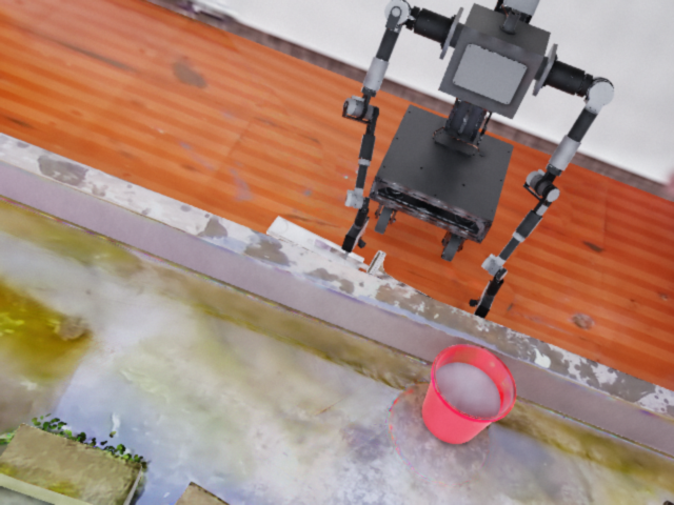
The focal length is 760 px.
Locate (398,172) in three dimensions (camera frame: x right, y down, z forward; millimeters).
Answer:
(251, -328, 3077)

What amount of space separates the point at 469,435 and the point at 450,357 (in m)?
0.281

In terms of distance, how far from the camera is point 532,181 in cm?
282.6

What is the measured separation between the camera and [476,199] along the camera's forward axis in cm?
307.5

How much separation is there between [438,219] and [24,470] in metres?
1.772

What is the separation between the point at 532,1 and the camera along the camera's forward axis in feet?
8.146

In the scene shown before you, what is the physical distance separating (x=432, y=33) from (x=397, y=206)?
727 millimetres

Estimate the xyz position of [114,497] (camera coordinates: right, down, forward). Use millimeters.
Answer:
(-664, 730, 2254)

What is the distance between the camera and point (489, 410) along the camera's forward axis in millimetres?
2669

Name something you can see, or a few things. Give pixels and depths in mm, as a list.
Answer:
- red bucket (453, 396): 2676 mm

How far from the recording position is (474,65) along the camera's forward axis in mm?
2701

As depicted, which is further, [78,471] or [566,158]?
[566,158]

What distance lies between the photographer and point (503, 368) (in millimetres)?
2703

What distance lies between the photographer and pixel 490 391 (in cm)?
272.4

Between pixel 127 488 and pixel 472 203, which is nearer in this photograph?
pixel 127 488

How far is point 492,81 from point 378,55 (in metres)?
0.442

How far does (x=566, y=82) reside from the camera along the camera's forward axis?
8.804 ft
